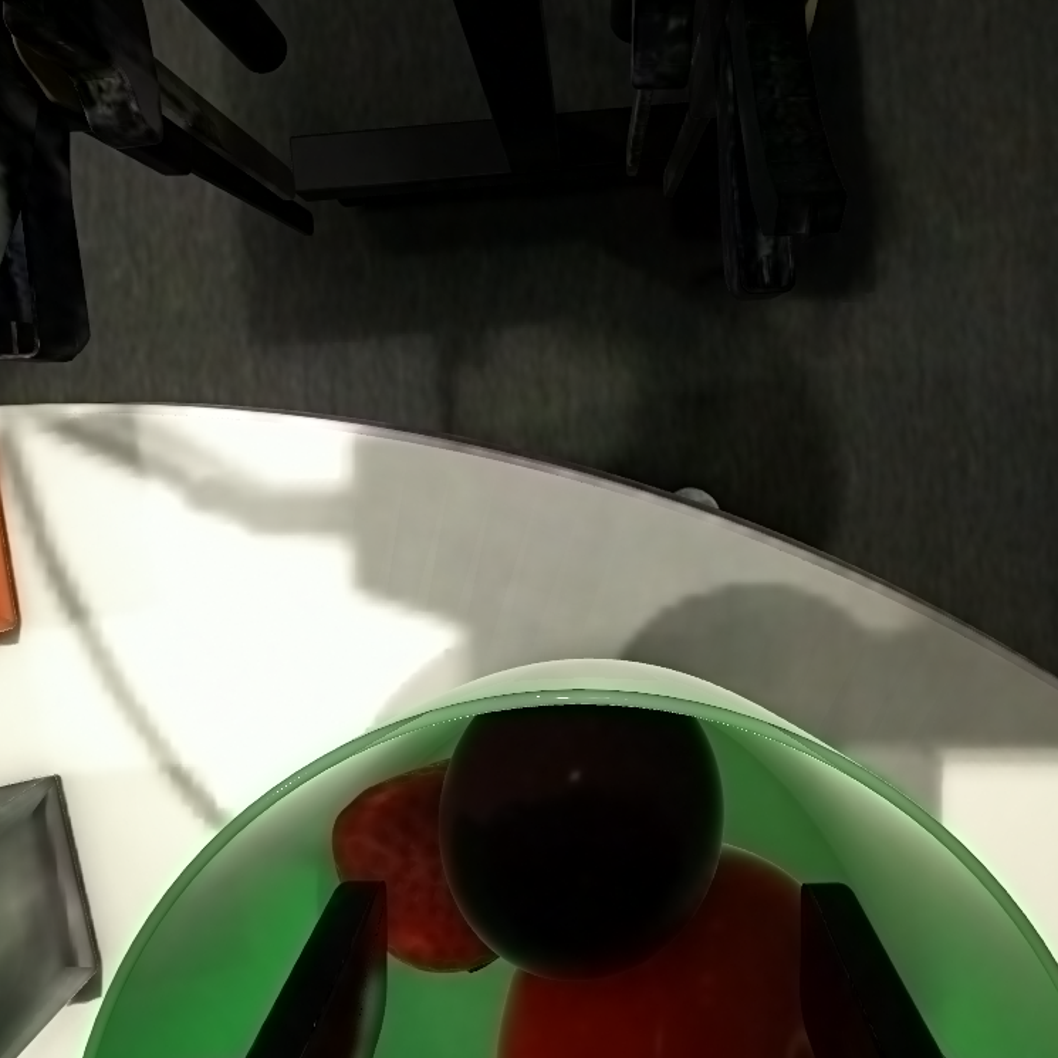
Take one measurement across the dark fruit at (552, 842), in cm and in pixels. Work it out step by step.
Physical size ~ 4.9 cm
Opposite edges: (438, 842), (722, 842)
Size in pixels = 722 - 438 = 284 px
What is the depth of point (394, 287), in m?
0.919
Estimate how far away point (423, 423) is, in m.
0.918
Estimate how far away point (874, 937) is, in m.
0.088
